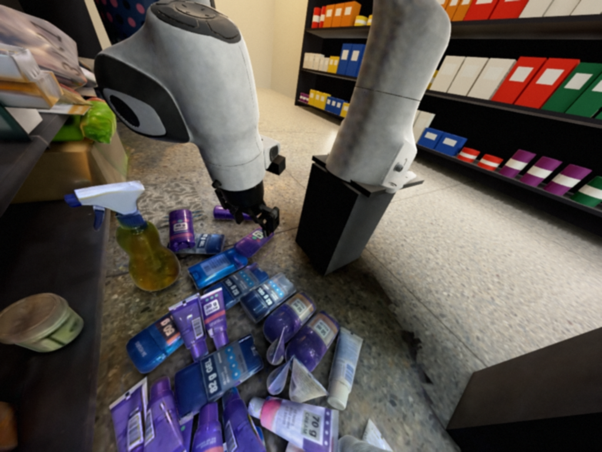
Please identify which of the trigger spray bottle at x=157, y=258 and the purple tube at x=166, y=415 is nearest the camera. purple tube
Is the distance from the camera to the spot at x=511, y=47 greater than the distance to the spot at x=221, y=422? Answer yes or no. Yes.
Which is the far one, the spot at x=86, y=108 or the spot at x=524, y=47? spot at x=524, y=47
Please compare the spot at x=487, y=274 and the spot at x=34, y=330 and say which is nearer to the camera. spot at x=34, y=330
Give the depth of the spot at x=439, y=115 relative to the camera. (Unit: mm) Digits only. 1475
